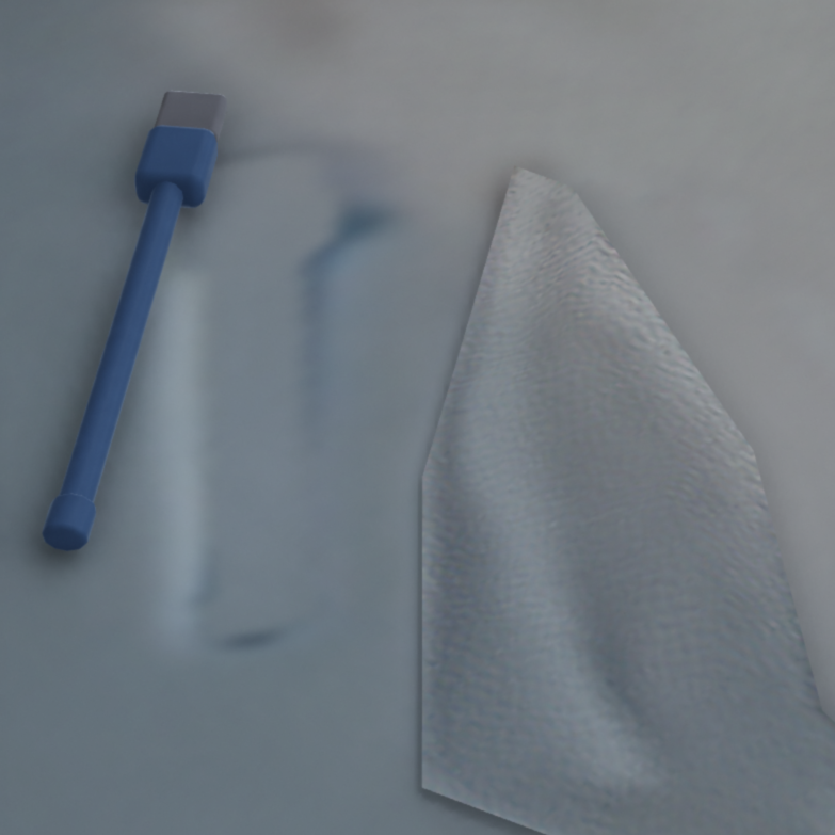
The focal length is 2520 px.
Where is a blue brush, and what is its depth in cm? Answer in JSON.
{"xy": [169, 181], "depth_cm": 45.8}
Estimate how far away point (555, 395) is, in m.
0.42
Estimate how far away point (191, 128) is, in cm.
46.6
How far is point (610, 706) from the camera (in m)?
0.38
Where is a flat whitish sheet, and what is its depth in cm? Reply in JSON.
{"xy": [645, 699], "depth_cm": 38.1}
